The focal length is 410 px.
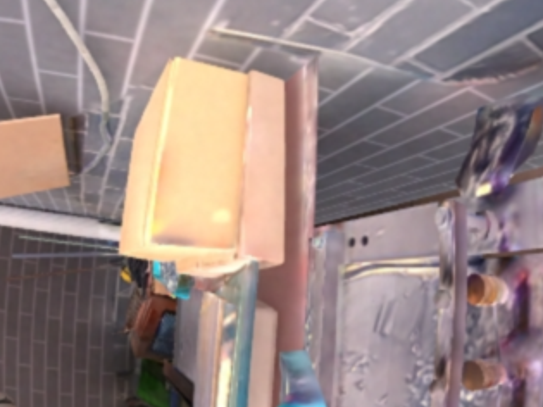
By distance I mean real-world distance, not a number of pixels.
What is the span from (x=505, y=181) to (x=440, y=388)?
122 millimetres

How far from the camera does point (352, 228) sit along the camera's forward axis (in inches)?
13.89

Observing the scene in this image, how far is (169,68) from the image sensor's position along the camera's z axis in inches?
16.14

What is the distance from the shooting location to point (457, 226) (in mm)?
202

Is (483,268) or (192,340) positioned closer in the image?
(483,268)

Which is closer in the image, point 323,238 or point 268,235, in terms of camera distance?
point 323,238

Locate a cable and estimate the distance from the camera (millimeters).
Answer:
(62, 19), 354 millimeters

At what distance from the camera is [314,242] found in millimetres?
353

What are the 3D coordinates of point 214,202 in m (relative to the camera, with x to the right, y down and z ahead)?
(-0.055, -0.001, 0.401)

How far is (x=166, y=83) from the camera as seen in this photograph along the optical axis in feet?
1.350

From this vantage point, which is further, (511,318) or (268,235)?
(268,235)

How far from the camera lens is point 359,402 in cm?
30.9

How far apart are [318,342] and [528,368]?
183 millimetres

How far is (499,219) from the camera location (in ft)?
0.711

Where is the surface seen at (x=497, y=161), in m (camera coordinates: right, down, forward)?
(0.136, -0.026, 0.224)

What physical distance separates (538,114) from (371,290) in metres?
0.188

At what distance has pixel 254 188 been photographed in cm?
40.6

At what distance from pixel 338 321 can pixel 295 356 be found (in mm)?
211
